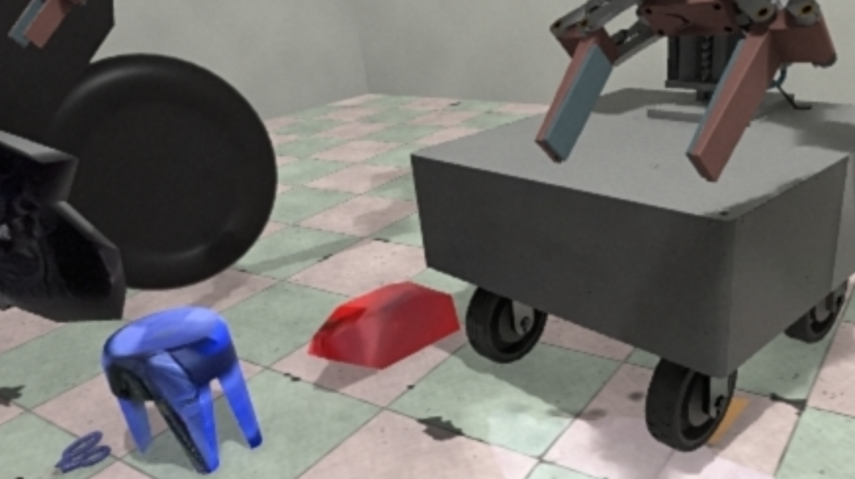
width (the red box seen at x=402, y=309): 5.5 in
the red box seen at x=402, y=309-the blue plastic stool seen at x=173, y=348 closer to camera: the blue plastic stool
